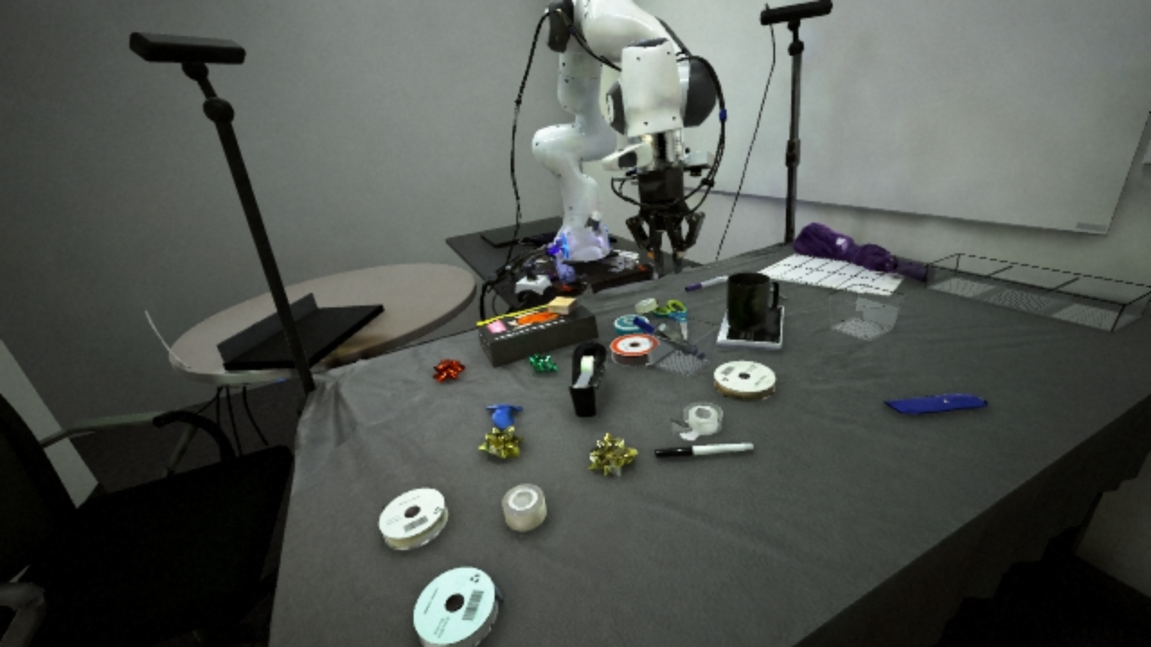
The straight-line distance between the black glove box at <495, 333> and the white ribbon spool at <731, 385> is 19 in.
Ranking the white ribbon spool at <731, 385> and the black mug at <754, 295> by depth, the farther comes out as the black mug.
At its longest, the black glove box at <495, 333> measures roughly 10 in.
